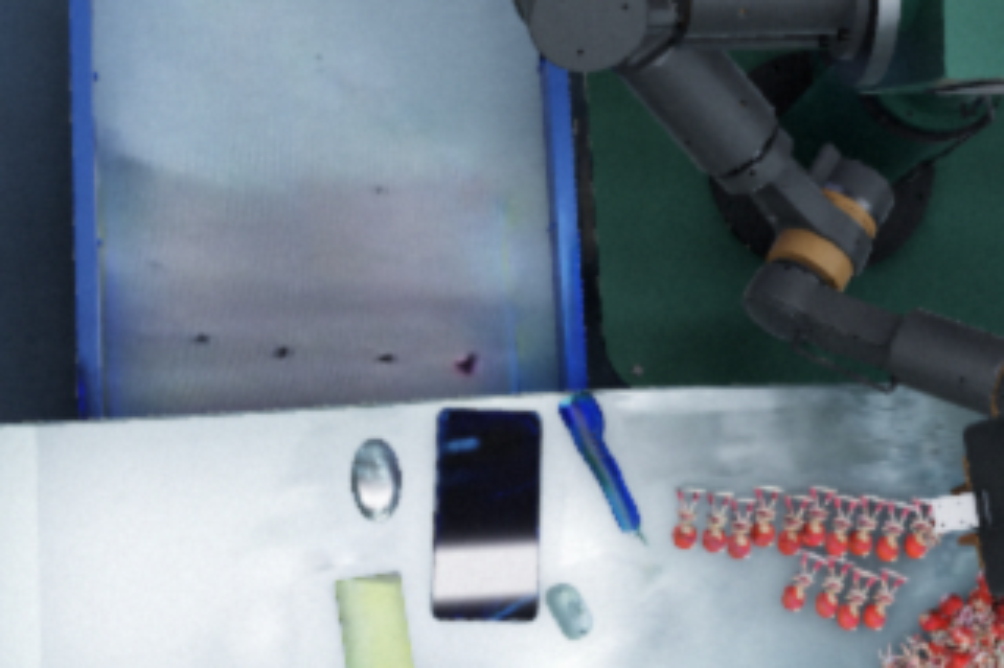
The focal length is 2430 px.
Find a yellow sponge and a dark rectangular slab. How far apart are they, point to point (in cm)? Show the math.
Yellow sponge: at (378, 641), depth ≈ 197.5 cm
Dark rectangular slab: at (503, 540), depth ≈ 200.5 cm
Difference across the image ≈ 12.7 cm
Depth difference = 200.5 - 197.5 = 3.0 cm
Distance = √(difference across the image² + depth difference²) = √(12.7² + 3.0²) = 13.0 cm
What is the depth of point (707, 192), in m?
2.62
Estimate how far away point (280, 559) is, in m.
1.99
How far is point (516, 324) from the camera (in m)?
2.27
